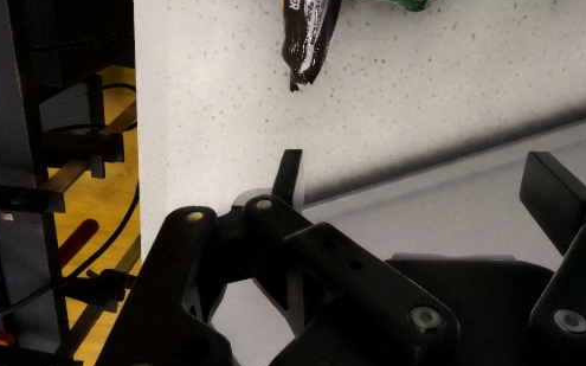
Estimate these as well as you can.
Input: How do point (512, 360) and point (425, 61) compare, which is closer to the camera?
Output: point (512, 360)
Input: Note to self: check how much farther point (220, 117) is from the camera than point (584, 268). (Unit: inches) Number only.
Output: 7.4
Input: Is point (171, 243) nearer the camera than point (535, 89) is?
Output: Yes.
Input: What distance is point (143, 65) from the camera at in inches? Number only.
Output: 10.0
